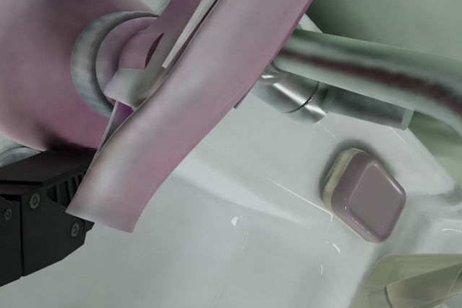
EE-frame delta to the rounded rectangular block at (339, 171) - right by 0.125 m, down by 0.107 m, forward by 0.224 m
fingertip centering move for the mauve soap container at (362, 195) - right by 0.147 m, down by 0.130 m
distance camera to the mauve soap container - 0.424 m
